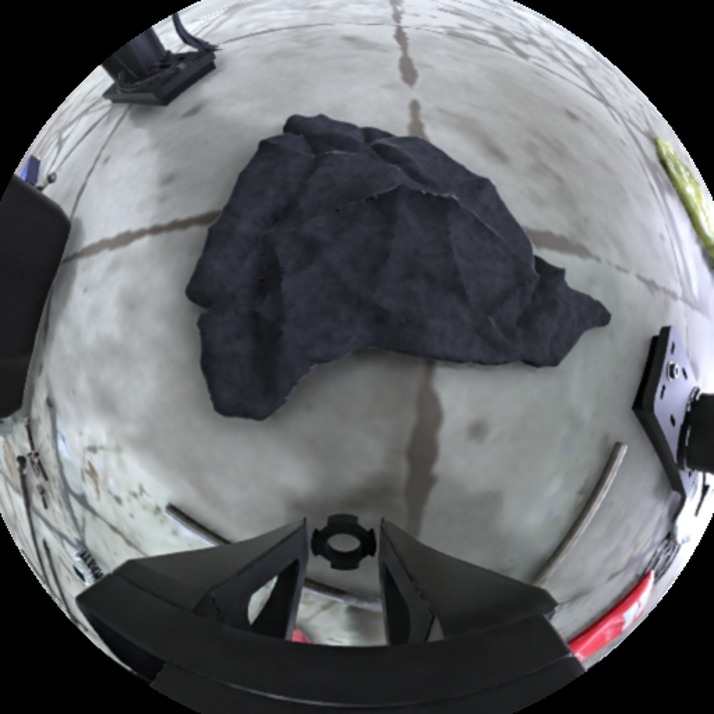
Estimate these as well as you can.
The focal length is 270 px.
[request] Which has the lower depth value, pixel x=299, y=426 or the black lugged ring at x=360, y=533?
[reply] the black lugged ring at x=360, y=533
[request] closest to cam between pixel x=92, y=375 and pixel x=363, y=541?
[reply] pixel x=363, y=541
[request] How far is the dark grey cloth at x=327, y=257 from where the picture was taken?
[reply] about 9.5 cm
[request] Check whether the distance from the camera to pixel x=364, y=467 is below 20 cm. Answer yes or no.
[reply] yes
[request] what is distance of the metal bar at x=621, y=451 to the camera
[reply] about 10.1 cm
